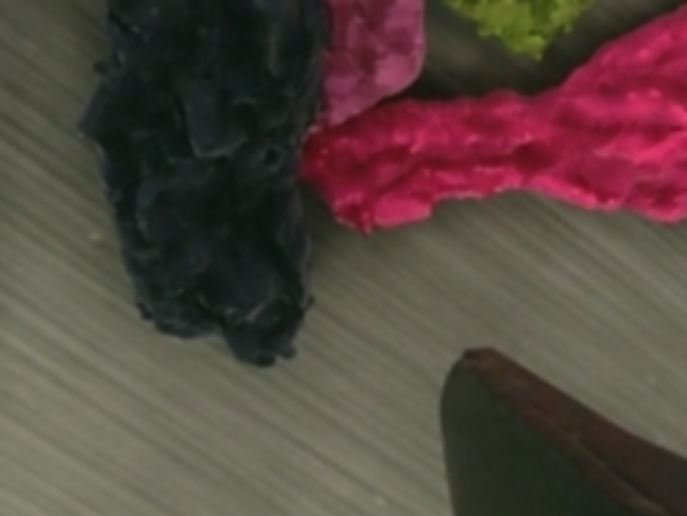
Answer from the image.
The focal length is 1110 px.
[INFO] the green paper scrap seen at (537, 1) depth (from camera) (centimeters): 19.5
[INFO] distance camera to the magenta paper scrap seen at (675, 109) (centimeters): 19.8
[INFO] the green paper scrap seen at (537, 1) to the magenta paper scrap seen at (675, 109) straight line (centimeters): 3.0
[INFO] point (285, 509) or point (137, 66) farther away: point (285, 509)
